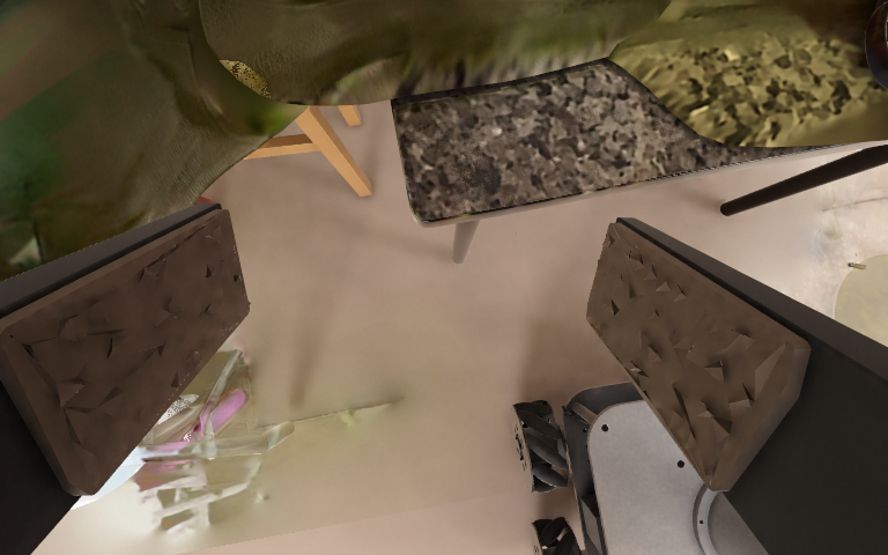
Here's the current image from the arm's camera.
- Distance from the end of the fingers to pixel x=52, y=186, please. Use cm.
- around 43.6 cm
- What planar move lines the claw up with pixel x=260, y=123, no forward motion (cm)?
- left by 11.7 cm, up by 2.0 cm
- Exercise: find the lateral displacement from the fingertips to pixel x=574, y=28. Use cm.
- right by 8.9 cm
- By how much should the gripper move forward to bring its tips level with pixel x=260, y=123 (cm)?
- around 20.9 cm
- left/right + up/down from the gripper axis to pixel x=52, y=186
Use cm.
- left by 33.9 cm, down by 3.6 cm
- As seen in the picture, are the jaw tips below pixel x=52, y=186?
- yes
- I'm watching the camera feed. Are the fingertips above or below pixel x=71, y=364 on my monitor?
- above
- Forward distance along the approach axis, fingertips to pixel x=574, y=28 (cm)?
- around 18.1 cm
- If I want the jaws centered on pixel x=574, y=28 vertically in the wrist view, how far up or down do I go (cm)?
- up by 7.3 cm
